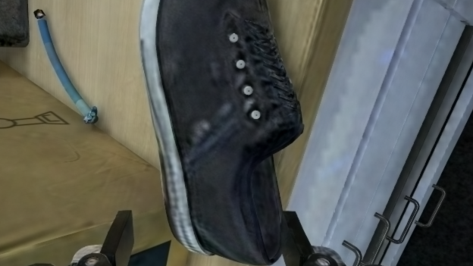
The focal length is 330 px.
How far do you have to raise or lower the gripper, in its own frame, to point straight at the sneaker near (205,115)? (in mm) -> 49 mm up
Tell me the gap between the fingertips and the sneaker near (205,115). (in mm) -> 58 mm
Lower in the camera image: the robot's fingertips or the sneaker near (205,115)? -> the robot's fingertips
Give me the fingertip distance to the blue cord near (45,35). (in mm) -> 419 mm
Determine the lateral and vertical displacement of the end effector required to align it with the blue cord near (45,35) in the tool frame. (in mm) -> 229 mm left / 80 mm up
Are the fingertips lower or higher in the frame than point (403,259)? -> higher
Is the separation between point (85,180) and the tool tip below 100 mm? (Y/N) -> N
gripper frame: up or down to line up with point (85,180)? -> down
